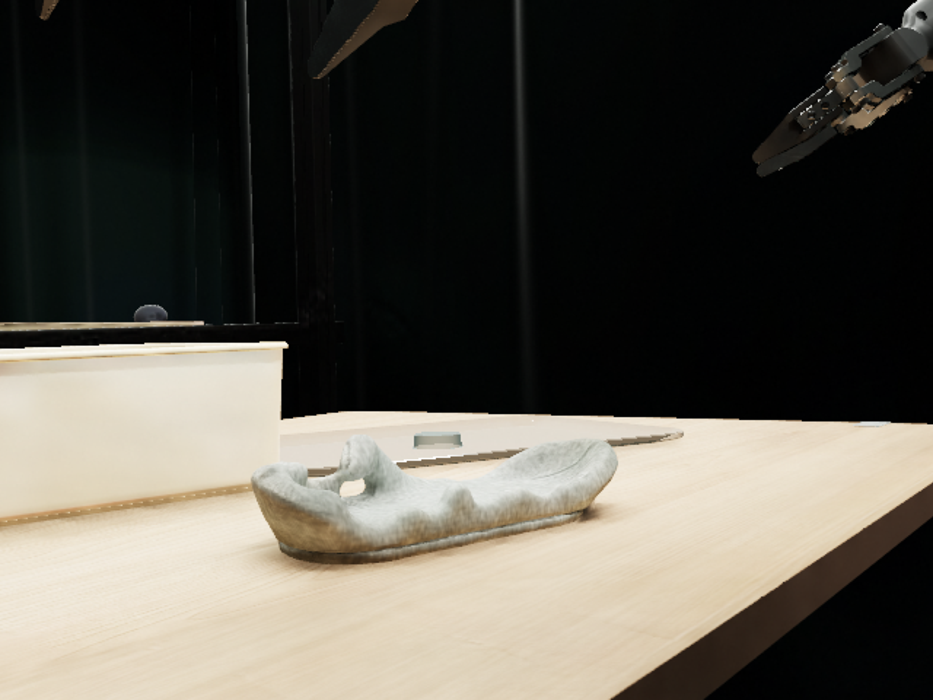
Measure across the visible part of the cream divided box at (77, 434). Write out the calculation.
Real size ~ 8.1 cm
Endpoints: (74, 347), (81, 516)
Apparent size = sqrt((81 - 74)**2 + (516 - 347)**2) = 169 px
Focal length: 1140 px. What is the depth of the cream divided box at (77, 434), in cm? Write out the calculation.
Depth = focal length * real size / apparent size = 1140 * 8.1 / 169 = 54.6 cm
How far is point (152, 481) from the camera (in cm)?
55.6
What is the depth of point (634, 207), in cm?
201.8
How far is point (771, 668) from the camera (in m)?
1.838
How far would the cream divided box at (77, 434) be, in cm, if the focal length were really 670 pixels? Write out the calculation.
Depth = focal length * real size / apparent size = 670 * 8.1 / 169 = 32.1 cm
